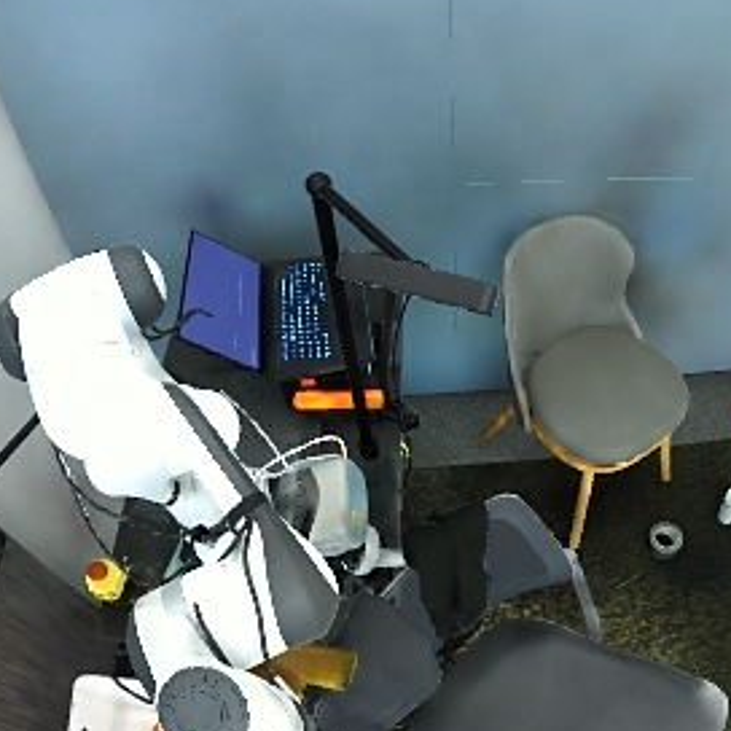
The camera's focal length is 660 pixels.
[request] which is deeper the laptop at x=237, y=305 or the black cloth at x=455, y=546
Reply in plain English.
[reply] The laptop is the more distant one.
[request] What is the depth value of the surface at x=506, y=463? Reply in plain English.
[reply] About 85.6 inches from the camera.
[request] Judge whether the surface at x=716, y=501 lies more than 100 inches away from the camera.
[reply] nope
